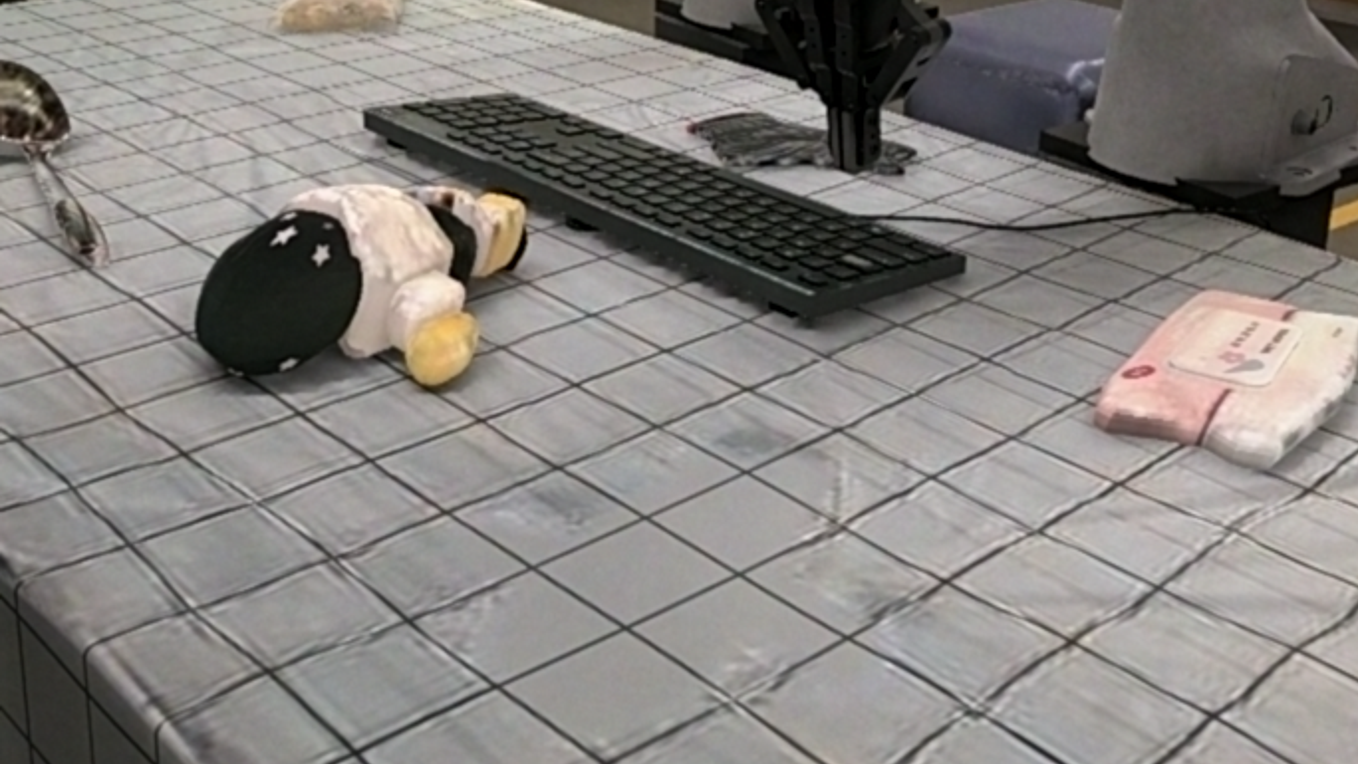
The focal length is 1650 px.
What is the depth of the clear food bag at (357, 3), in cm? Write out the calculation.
True size ≈ 10.4 cm
Edges: (284, 3), (404, 3)
Size in the image = 404 − 284 = 120 px
Depth = focal length × true size / size in the image = 1650 × 10.4 / 120 = 143.0 cm
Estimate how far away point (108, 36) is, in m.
1.40
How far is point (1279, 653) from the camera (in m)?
0.60
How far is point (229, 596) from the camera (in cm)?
61.8
